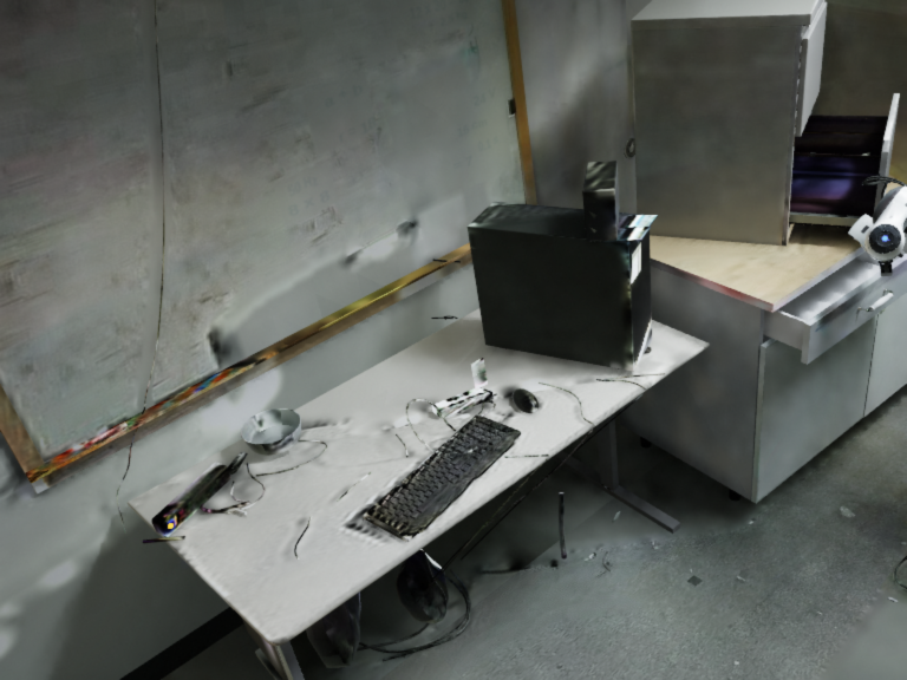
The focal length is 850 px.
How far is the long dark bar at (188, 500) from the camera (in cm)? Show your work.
Physical size: about 30.4 cm
Opposite edges: (155, 532), (241, 452)
Size in the image = sqrt((241 - 155)^2 + (532 - 452)^2) = 117 px
Depth = focal length * physical size / size in the image = 850 * 30.4 / 117 = 220.9 cm
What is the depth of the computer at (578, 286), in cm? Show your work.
Physical size: about 51.7 cm
Opposite edges: (475, 278), (650, 293)
Size in the image = sqrt((650 - 475)^2 + (293 - 278)^2) = 176 px
Depth = focal length * physical size / size in the image = 850 * 51.7 / 176 = 249.7 cm
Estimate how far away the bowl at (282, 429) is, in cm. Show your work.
Physical size: about 17.7 cm
Opposite edges: (240, 432), (301, 432)
Size in the image = 301 - 240 = 61 px
Depth = focal length * physical size / size in the image = 850 * 17.7 / 61 = 246.6 cm
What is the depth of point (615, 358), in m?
2.46
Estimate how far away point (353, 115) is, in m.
2.38
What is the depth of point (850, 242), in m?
2.52
